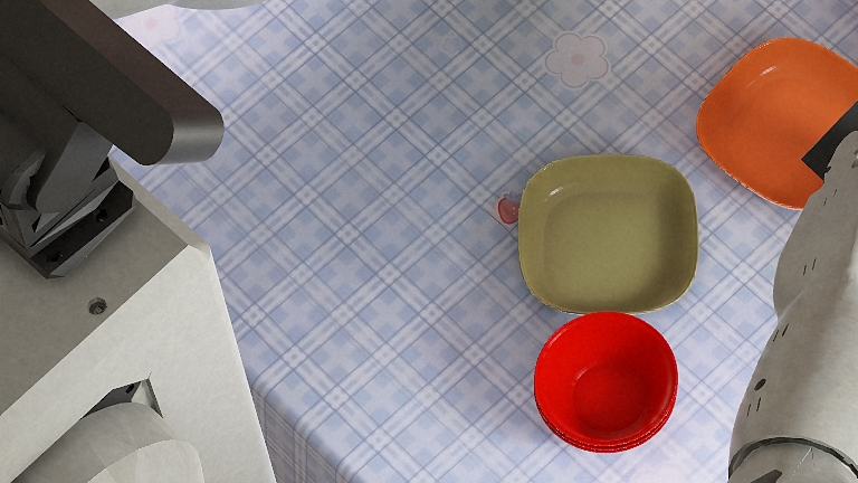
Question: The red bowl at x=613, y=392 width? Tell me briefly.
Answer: Best guess: 0.4 feet.

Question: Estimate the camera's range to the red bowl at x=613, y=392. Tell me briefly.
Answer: I'd estimate 7.0 feet.

